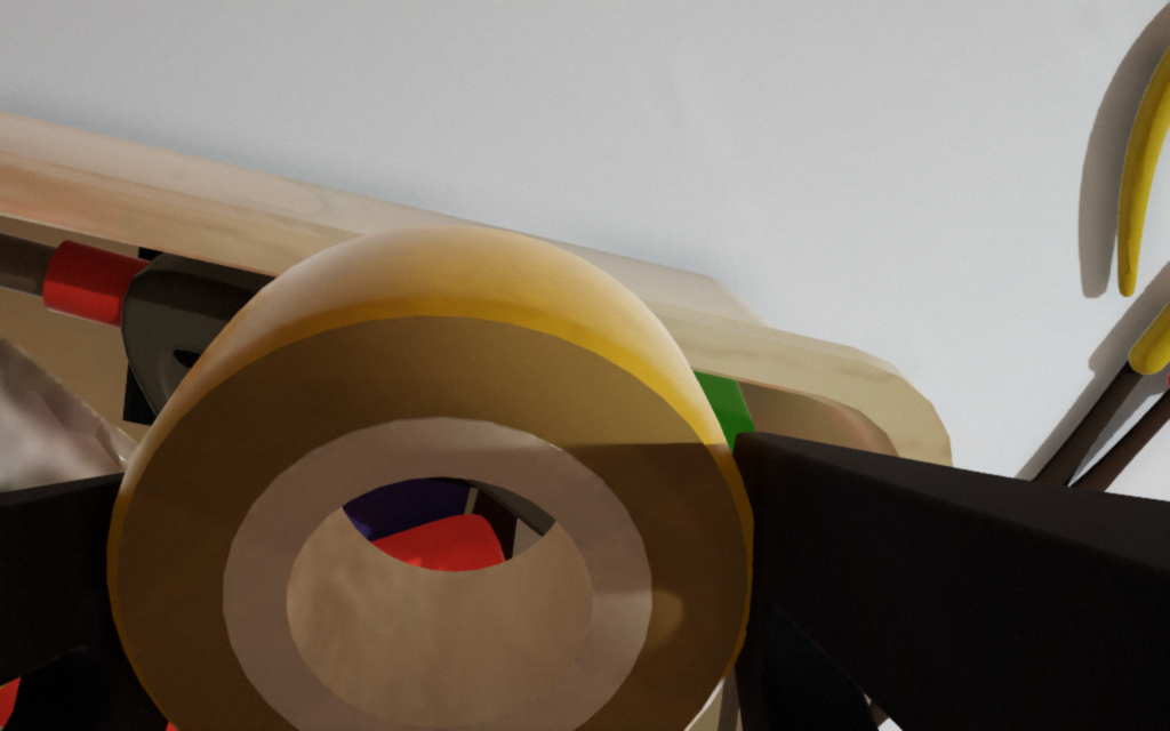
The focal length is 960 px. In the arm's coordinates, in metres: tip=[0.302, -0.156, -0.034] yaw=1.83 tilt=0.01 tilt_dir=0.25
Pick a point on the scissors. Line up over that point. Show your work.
Scissors: at (1155, 93)
Spot straight below the gripper: (512, 297)
Gap right in the image ≈ 0.129 m
Gap up in the image ≈ 0.020 m
Image right, in the arm's axes = (cos(yaw), sin(yaw)) = (cos(1.83), sin(1.83)) = (-0.256, 0.967)
Image up, in the arm's axes = (-sin(yaw), cos(yaw)) = (-0.967, -0.256)
Move = gap right * image right + gap up * image up = 0.129 * (-0.256, 0.967) + 0.020 * (-0.967, -0.256) = (-0.052, 0.120) m
Goal = tip + move = (0.302, -0.156) + (-0.052, 0.120) = (0.250, -0.036) m
Distance to move = sqrt((-0.052)^2 + 0.120^2) = 0.131 m
Lined up before moving (within 0.02 m)? 0.131 >= 0.02, so no
